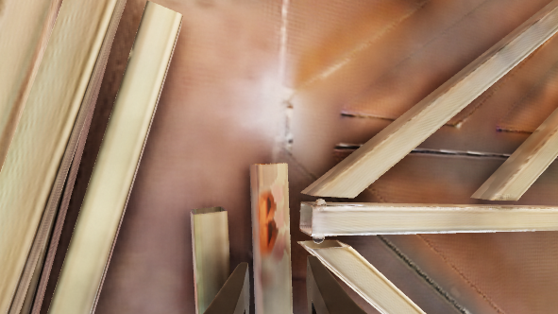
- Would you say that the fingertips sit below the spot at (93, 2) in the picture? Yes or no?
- Yes.
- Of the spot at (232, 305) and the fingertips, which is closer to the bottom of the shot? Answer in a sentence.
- The spot at (232, 305) is nearer the bottom of the shot than the fingertips.
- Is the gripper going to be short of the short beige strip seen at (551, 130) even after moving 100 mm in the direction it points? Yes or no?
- no
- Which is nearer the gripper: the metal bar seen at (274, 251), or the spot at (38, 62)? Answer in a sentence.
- Of the metal bar seen at (274, 251) and the spot at (38, 62), the fingers are closer to the metal bar seen at (274, 251).
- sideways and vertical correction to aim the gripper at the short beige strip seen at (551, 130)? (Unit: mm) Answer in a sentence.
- To face the short beige strip seen at (551, 130) head-on, the hand should translate 151 mm to the right and 27 mm up.
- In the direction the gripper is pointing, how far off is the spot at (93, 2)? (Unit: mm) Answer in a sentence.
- Along where the gripper points, the separation between its tips and the spot at (93, 2) is 9 mm.
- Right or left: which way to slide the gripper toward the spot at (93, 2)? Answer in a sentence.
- The spot at (93, 2) is positioned to the gripper's left.
